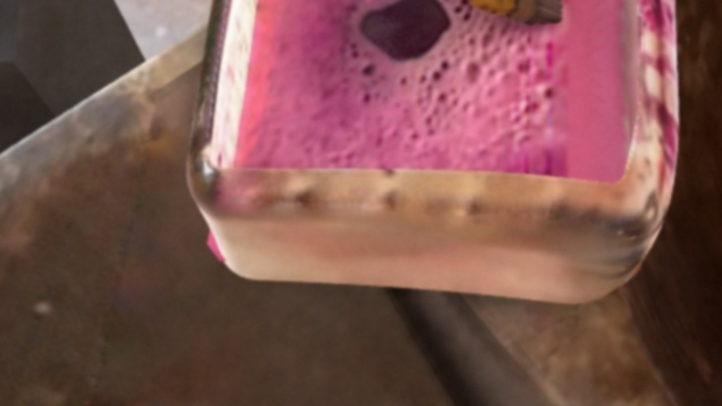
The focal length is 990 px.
Query: depth check: pixel [91, 403] vs pixel [391, 209], which is farther
Result: pixel [91, 403]
Query: Taking 200 centimeters as the threshold, is pixel [699, 313] beyond it from the camera?
Result: no
Query: What's the camera's distance to pixel [114, 216]? Answer in centimetres. Just the number.
Result: 51.2
